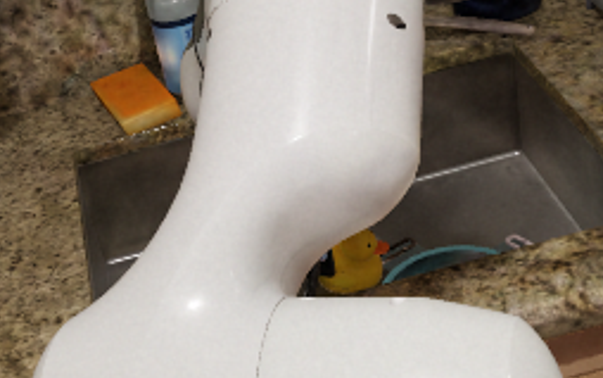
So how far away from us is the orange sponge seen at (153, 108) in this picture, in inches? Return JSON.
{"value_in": 56.9}
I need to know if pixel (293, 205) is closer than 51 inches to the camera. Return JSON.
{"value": true}
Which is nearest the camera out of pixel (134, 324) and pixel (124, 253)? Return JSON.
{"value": "pixel (134, 324)"}
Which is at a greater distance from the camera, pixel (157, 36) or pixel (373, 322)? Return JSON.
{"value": "pixel (157, 36)"}
